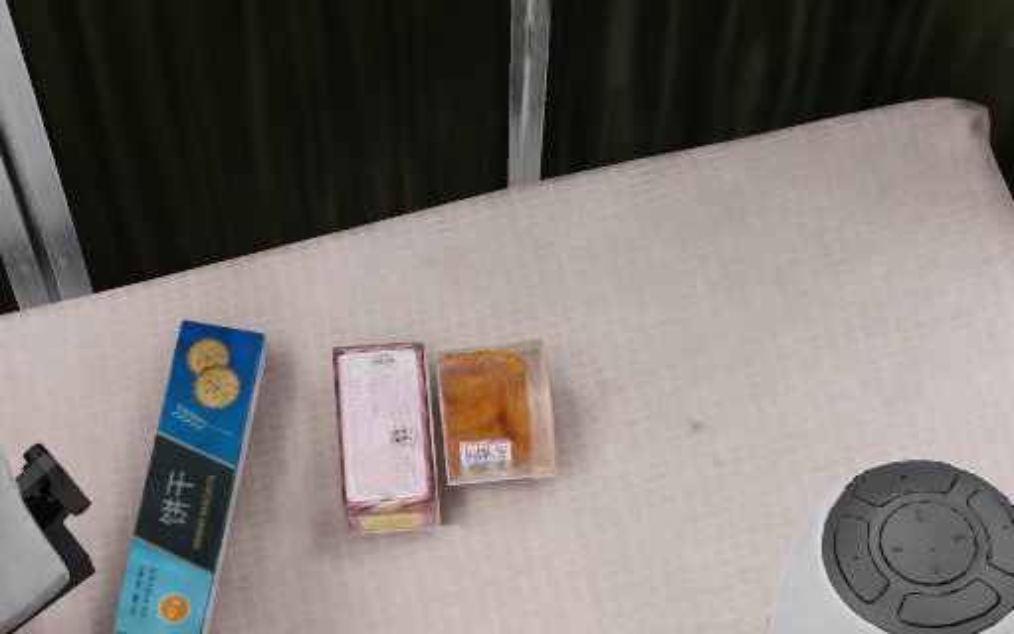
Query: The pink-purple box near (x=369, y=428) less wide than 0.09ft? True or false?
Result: false
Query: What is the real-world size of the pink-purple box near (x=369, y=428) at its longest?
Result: 0.4ft
